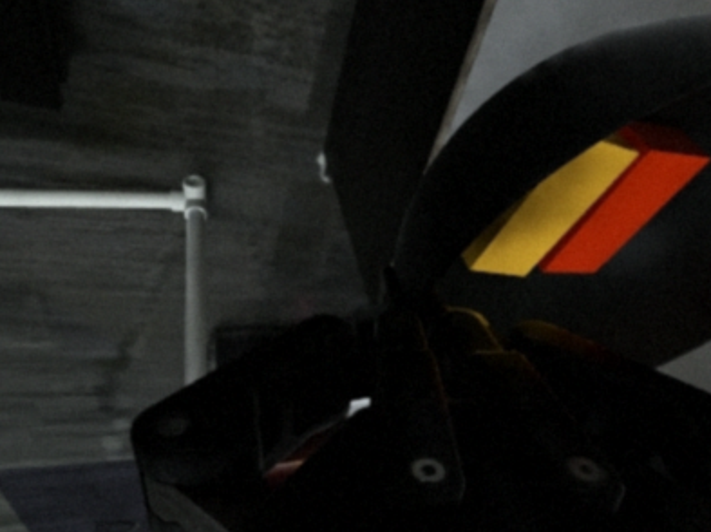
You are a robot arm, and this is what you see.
Is the orange toy brick at column 637, row 194 leftwards compared to the claw? Format: JSON
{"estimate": false}
would 0.04 m of forward travel leave the gripper short of the orange toy brick at column 637, row 194
Format: JSON
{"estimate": false}
On the wrist camera, does the arm need to shift up or down to be pointed dead at the orange toy brick at column 637, row 194? Format: JSON
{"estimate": "up"}
